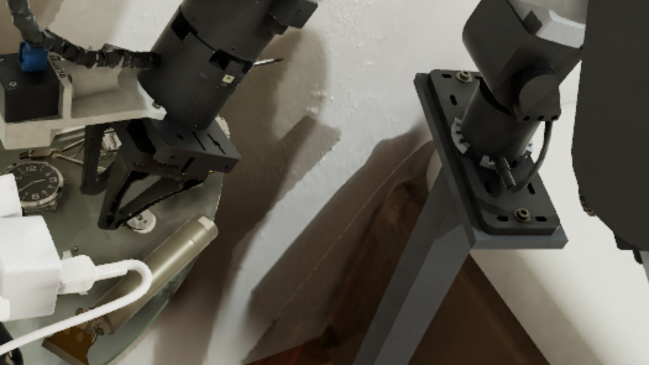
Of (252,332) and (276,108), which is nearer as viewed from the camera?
(276,108)

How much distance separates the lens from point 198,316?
110.3cm

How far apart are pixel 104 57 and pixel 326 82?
0.432m

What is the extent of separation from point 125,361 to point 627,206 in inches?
37.67

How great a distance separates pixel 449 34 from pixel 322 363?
0.702 meters

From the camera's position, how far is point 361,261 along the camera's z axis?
1196 millimetres

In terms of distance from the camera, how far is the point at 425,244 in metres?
0.781

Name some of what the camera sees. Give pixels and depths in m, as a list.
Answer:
- thin cord (48, 330): 0.285 m
- white charger plug (17, 282): 0.270 m

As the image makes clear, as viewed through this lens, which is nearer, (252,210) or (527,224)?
(527,224)

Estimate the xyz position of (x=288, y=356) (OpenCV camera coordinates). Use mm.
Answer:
(-63, 307, 1351)

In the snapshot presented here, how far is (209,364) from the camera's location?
124.9cm

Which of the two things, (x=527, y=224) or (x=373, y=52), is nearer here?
(x=527, y=224)

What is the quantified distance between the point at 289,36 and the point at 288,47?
0.048ft

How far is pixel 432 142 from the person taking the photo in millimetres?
1050

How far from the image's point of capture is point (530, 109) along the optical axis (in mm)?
601

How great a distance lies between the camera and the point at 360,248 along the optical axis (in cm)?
119.2

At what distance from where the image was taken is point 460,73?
0.749 metres

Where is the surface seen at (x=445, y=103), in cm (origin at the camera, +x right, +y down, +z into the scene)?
(11.4, -7.4, 72.1)
